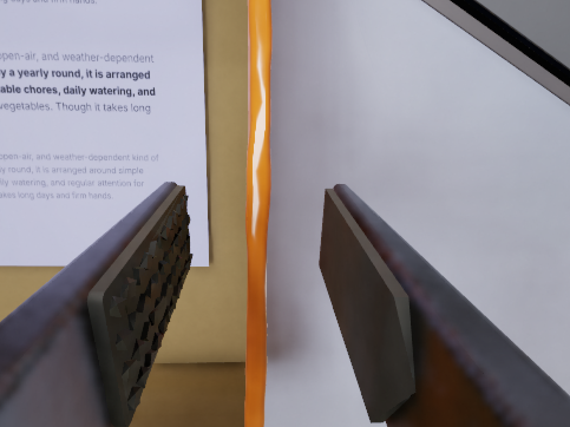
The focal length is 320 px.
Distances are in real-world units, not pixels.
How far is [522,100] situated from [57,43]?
300 millimetres

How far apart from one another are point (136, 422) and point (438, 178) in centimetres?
25.7

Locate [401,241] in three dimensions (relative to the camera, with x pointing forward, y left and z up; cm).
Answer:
(5.7, -2.0, -0.5)

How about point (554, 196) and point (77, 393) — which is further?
point (554, 196)

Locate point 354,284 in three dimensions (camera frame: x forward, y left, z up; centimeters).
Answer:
(6.2, -1.3, -1.3)

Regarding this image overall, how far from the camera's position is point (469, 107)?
22.5 cm

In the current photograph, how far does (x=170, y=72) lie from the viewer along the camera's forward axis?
0.622 feet

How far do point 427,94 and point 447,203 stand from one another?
79mm

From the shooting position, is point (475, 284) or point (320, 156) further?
point (475, 284)

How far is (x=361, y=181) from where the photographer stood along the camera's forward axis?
23.2 centimetres

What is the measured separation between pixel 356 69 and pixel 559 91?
5.48 inches

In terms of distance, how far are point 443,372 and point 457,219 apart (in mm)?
235

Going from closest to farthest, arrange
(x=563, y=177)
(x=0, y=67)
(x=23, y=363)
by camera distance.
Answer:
(x=23, y=363) < (x=0, y=67) < (x=563, y=177)

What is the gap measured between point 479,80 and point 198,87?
0.609 ft

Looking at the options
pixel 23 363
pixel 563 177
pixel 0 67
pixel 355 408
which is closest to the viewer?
pixel 23 363

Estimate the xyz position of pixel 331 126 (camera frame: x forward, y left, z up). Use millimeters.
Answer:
(220, -31, 60)

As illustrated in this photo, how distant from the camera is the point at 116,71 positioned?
187mm

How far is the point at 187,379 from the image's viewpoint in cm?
23.5

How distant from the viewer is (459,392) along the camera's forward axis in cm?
3.4

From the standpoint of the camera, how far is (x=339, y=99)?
0.216 metres

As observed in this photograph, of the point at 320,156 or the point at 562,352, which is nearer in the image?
the point at 320,156

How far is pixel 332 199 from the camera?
0.262 ft

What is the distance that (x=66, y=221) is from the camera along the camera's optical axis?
0.205 meters
